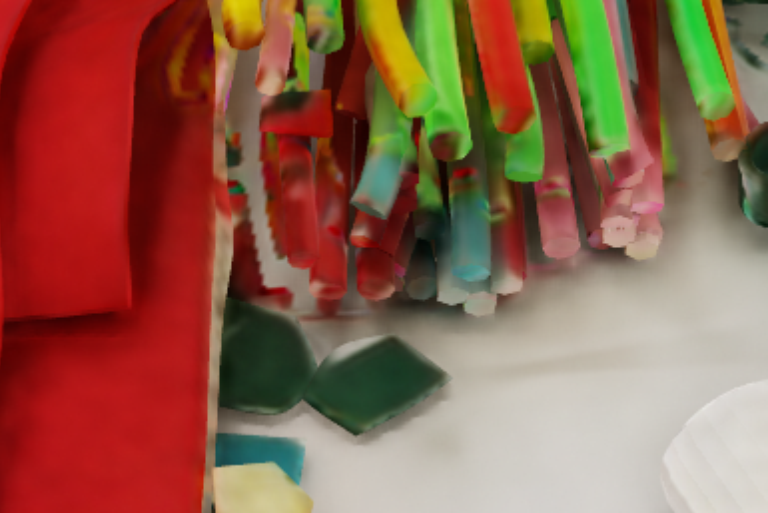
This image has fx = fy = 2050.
Q1. Does the green scrap near (409,378) stretch wider than 2 inches?
A1. No.

Q2. what is distance between the bright green strand near (611,106) and the green scrap near (409,378)
A2. The bright green strand near (611,106) and the green scrap near (409,378) sit about 2 inches from each other.

Q3. I'd like the distance from the camera to the bright green strand near (611,106).
A3. By my estimate, the bright green strand near (611,106) is 13 inches from the camera.

